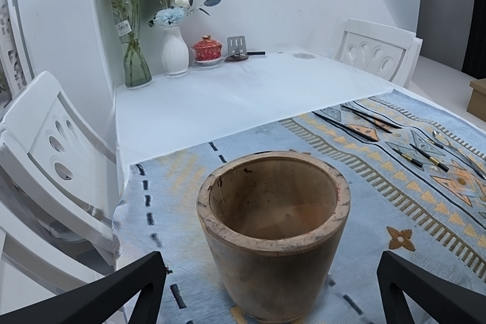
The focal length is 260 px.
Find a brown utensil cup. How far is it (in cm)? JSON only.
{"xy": [296, 209], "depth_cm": 21.4}
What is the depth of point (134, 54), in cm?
66.0
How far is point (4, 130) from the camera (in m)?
0.20
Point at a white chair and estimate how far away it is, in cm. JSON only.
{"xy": [91, 183], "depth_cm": 41.3}
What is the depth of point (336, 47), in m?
0.98
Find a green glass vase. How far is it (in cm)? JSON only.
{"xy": [127, 32], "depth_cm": 60.5}
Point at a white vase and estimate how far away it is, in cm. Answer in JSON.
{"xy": [178, 57], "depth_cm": 72.0}
